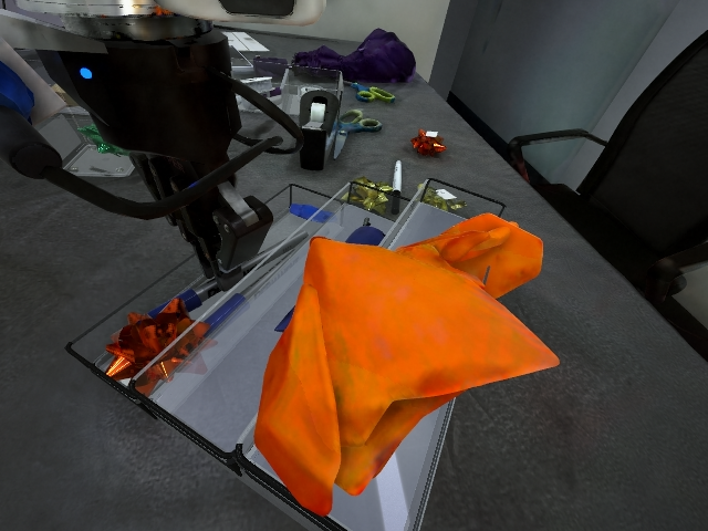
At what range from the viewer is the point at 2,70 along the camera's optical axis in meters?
0.073

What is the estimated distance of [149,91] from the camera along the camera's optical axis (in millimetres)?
136

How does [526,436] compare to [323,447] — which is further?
[526,436]

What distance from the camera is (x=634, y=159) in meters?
0.936

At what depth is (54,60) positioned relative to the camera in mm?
126

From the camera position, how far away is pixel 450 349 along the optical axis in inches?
4.56

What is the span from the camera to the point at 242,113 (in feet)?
1.868

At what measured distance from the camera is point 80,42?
0.117 metres

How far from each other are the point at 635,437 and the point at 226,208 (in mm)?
345

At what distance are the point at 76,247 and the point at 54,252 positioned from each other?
0.057 ft

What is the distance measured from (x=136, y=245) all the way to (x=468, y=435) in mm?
352

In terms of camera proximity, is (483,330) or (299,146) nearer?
(483,330)

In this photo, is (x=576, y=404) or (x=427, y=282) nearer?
(x=427, y=282)

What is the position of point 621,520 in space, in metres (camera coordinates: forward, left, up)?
(0.200, -0.175, -0.167)

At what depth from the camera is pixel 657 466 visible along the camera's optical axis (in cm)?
22.6

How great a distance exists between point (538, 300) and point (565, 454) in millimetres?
150

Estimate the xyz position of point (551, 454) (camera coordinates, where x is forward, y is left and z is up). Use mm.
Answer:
(223, -144, -138)
